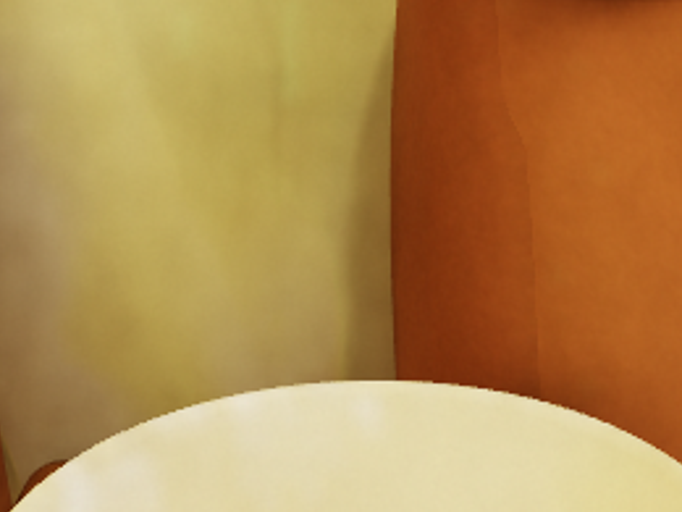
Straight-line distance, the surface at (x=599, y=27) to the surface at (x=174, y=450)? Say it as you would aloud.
one hundred fifteen millimetres
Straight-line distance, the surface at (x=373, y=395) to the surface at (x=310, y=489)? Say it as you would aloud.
twenty millimetres
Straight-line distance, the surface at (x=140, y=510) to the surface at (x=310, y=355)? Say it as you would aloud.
two hundred thirty-four millimetres
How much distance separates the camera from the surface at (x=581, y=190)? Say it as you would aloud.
one hundred twenty millimetres
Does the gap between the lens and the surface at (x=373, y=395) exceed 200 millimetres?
nope
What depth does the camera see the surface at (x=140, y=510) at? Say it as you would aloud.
eighty-nine millimetres
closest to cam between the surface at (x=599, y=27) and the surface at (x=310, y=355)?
the surface at (x=599, y=27)
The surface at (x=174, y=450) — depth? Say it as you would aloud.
ninety-four millimetres
